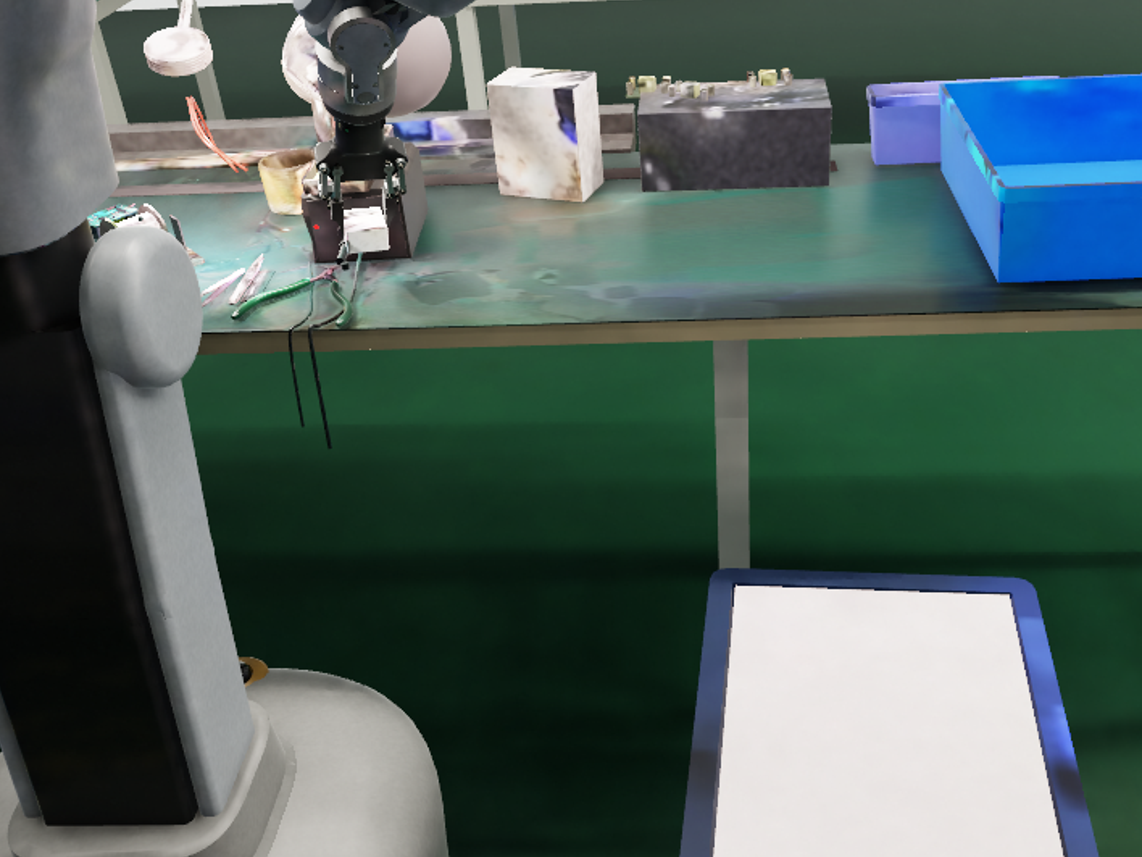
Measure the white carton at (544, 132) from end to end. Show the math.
Real size ≈ 16.4 cm
Endpoints: (540, 69), (550, 199)
Apparent size = √((550 − 540)² + (199 − 69)²) = 130 px
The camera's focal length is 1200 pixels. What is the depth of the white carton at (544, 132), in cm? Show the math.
Depth = focal length × real size / apparent size = 1200 × 16.4 / 130 = 151.4 cm
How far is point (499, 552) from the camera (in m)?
2.09
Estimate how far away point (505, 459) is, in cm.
233.8
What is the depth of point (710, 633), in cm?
130.0
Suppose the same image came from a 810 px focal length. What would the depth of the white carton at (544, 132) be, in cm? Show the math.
Depth = focal length × real size / apparent size = 810 × 16.4 / 130 = 102.2 cm
